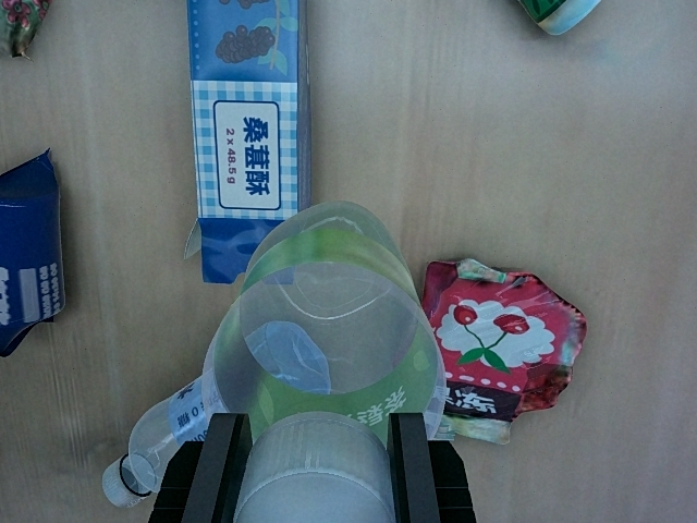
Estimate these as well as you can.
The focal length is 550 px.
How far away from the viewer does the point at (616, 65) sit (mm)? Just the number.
307
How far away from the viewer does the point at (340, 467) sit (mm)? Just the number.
97
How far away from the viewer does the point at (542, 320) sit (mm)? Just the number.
325
